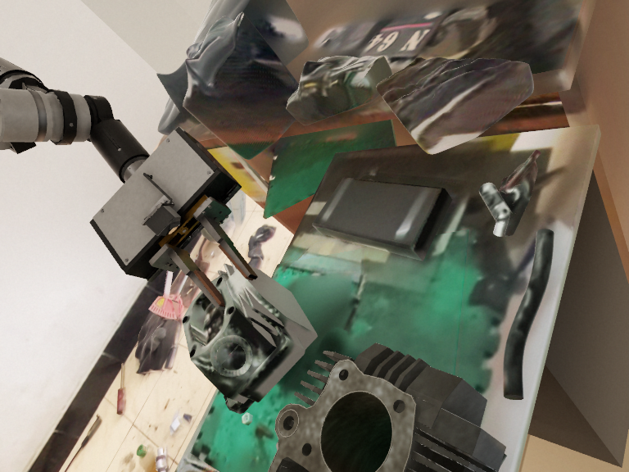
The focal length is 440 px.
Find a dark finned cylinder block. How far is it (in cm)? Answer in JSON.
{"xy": [409, 404], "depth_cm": 27.4}
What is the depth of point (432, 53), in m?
0.483
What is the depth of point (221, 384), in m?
0.397
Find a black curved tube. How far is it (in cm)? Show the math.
Location: (533, 292)
Edges: (508, 399), (544, 228)
Apparent size = √((544 - 508)² + (399 - 228)²) = 175 px
Actual size ≈ 14.8 cm
Distance from the camera = focal length · actual size / apparent size = 440 · 14.8 / 175 = 37.2 cm
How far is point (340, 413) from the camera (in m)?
0.313
